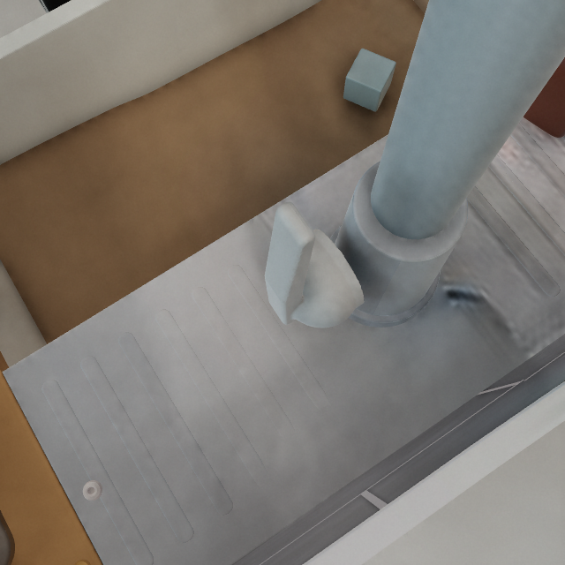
So how far is the spot at pixel 441,322 from the light blue-grey cube at 368,69 in cm? No need to be exact. Around 19 cm.
Estimate how far from the lens the tap lever at 306,258 is. Report lengths in cm. No need to be exact. It's roughly 15 cm from the lens.
distance from camera to the spot at pixel 480,225 in cm? No need to be exact. About 27 cm from the camera.
